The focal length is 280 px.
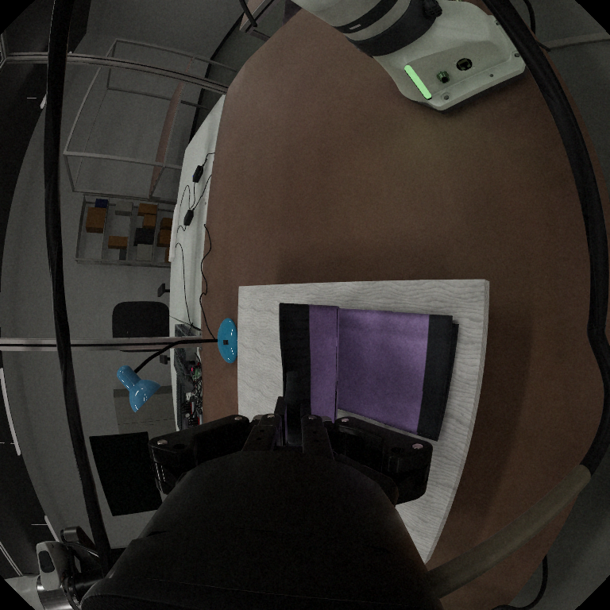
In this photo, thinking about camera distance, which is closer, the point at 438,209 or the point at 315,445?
the point at 315,445

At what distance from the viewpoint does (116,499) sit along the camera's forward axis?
970mm

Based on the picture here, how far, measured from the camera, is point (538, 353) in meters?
0.23

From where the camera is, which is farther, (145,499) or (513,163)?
(145,499)

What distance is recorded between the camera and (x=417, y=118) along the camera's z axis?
34.9cm

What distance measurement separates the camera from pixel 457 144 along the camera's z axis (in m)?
0.30

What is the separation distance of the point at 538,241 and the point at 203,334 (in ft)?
3.48

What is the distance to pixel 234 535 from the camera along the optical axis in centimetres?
3.3

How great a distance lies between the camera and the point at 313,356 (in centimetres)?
22.5

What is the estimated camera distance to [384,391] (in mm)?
293

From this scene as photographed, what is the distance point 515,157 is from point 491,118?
0.07 metres

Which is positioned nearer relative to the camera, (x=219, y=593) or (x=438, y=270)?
(x=219, y=593)

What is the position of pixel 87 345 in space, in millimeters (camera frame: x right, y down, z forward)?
(-761, 143, 771)

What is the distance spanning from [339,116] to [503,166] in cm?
35.7

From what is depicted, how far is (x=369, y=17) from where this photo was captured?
18.7cm

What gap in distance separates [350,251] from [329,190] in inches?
5.52

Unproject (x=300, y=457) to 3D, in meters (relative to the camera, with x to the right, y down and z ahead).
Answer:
(-0.001, 0.038, 0.062)

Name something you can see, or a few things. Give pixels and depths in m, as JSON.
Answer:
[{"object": "purple cloth", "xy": [367, 354], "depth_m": 0.315}]
